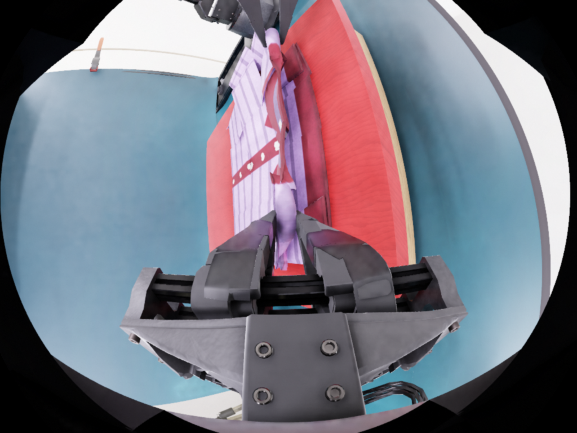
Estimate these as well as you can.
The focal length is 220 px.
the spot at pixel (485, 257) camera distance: 13.8 cm.
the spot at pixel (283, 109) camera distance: 18.7 cm.
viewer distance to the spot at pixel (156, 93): 62.6 cm.
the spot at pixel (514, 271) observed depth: 11.3 cm.
